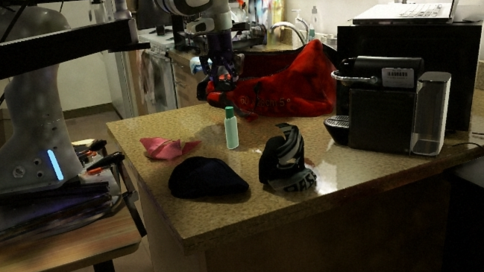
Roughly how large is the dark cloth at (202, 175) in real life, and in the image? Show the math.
True span ~ 16.5 cm
Opposite edges: (168, 180), (236, 172)
Span in the image = sqrt((236 - 168)**2 + (180 - 172)**2) = 68 px
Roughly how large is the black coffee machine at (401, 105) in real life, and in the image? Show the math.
True span ~ 23.0 cm
Opposite edges: (349, 99), (446, 111)
Span in the image = sqrt((446 - 349)**2 + (111 - 99)**2) = 98 px
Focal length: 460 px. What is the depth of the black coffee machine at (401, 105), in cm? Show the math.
Depth = focal length * true span / span in the image = 460 * 23.0 / 98 = 108.0 cm
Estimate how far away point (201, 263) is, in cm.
106.9
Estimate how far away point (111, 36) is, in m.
0.510
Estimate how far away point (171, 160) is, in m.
1.222
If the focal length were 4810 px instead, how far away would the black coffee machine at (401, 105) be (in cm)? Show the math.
Depth = focal length * true span / span in the image = 4810 * 23.0 / 98 = 1128.9 cm
